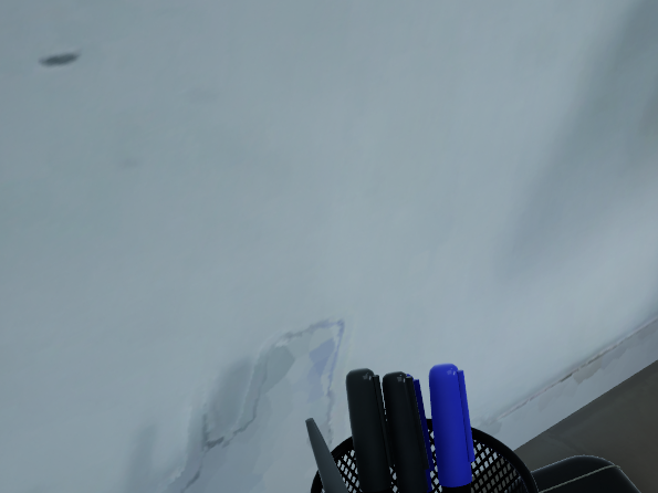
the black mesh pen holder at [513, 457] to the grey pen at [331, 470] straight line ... 7 cm
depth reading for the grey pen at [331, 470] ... 67 cm
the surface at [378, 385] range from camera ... 68 cm
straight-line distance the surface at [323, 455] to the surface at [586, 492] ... 16 cm
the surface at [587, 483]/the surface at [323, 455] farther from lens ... The surface at [587, 483]
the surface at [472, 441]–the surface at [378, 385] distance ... 4 cm
